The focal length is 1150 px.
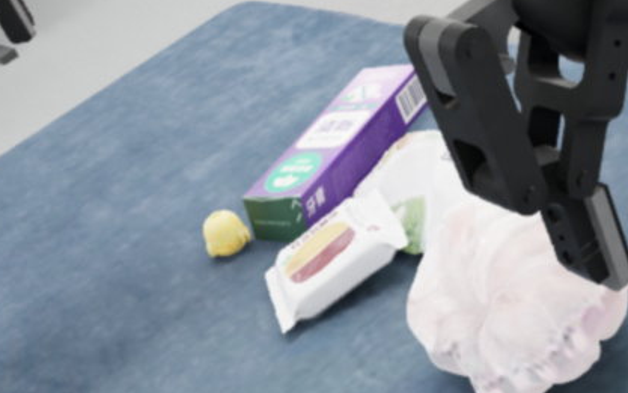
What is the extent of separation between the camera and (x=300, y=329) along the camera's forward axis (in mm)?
733

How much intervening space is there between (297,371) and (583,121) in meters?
0.408

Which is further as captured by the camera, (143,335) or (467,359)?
(143,335)

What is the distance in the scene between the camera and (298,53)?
3.739ft

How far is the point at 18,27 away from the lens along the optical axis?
784 millimetres

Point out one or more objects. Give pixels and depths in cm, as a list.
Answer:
- small yellow lumpy toy (225, 240): 83.9 cm
- small white snack bag (326, 265): 72.8 cm

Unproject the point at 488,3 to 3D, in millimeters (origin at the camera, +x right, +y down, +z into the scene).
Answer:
(46, -51, 303)

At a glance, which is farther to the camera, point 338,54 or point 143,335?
point 338,54

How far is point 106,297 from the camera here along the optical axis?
0.877m

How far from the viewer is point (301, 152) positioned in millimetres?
864

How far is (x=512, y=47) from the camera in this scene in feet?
3.120

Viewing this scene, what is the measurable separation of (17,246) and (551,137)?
76.4cm

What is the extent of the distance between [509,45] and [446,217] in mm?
398

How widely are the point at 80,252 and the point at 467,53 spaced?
28.06 inches

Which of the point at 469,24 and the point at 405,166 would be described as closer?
the point at 469,24

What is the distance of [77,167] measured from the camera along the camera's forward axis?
112.5 cm

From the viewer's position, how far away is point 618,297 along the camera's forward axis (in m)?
0.552

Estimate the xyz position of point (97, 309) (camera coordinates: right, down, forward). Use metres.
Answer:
(-0.162, 0.084, 0.867)
